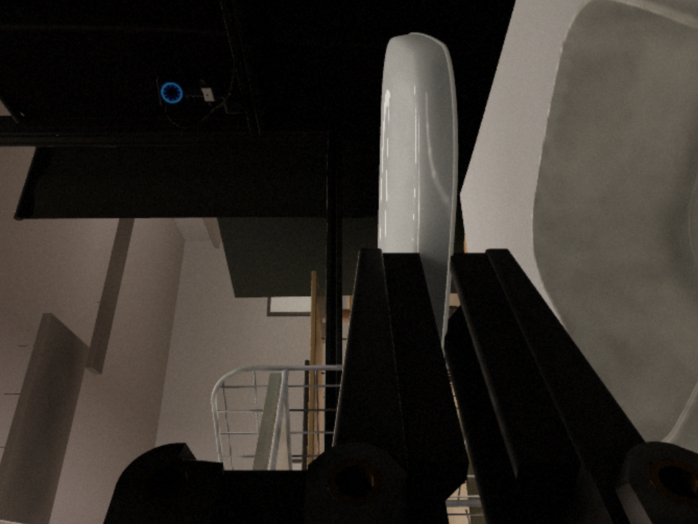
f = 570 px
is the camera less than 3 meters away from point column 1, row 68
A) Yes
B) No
A
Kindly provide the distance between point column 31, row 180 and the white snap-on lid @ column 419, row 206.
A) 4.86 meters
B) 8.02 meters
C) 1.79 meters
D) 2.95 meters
C
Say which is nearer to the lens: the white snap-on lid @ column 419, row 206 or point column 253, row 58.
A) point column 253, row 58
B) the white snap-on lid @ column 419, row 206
B
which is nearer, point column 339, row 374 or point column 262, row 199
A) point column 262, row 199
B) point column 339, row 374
B
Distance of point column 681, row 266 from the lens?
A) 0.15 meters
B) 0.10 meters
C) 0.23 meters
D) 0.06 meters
C
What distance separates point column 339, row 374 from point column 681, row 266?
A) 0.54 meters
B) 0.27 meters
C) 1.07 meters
C
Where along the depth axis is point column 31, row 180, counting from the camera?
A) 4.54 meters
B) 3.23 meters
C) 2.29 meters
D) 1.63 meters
D
